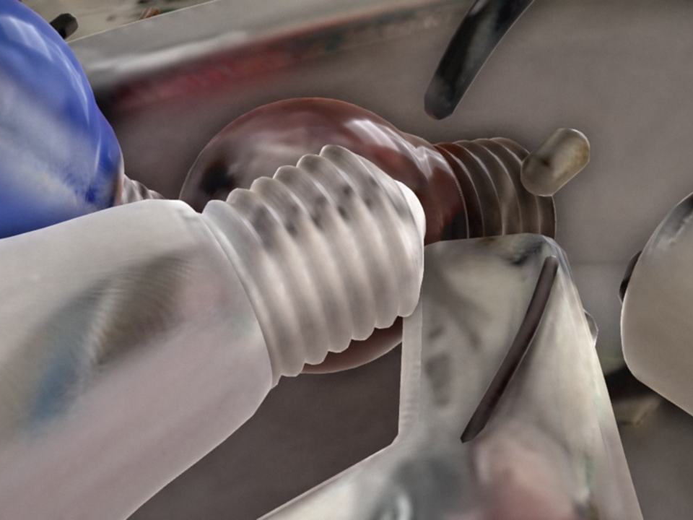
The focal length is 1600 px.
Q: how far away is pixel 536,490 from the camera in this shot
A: It's roughly 8 in from the lens.
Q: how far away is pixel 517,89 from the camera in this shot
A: It's roughly 11 in from the lens.
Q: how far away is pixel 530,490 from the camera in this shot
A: It's roughly 8 in from the lens.
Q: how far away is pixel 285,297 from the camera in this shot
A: It's roughly 8 in from the lens.
